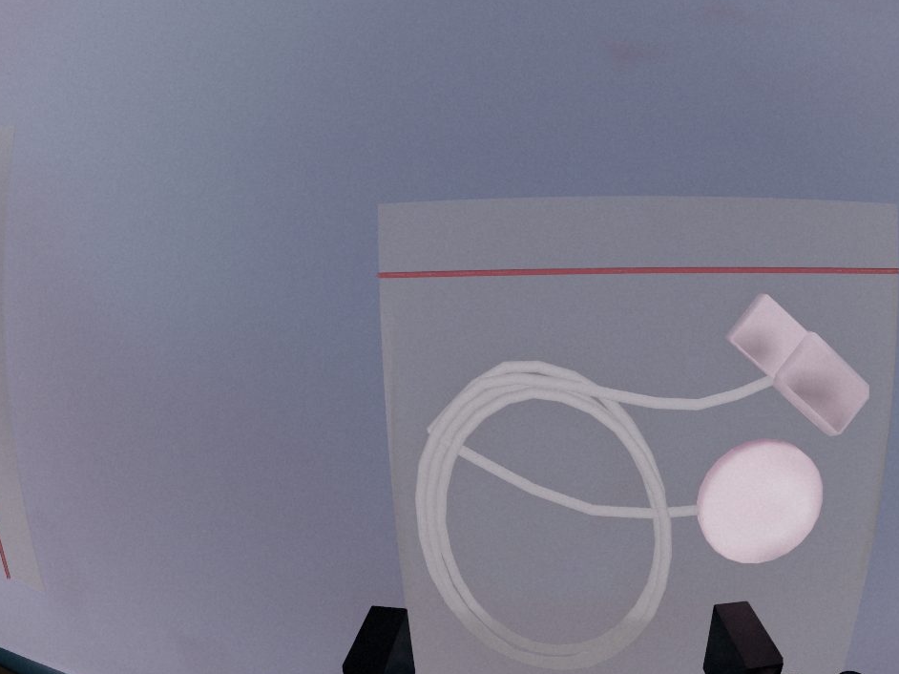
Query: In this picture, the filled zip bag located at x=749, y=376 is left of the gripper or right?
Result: That's right.
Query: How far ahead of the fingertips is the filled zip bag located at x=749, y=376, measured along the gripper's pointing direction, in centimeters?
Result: Roughly 1.4 centimeters ahead of the tips.
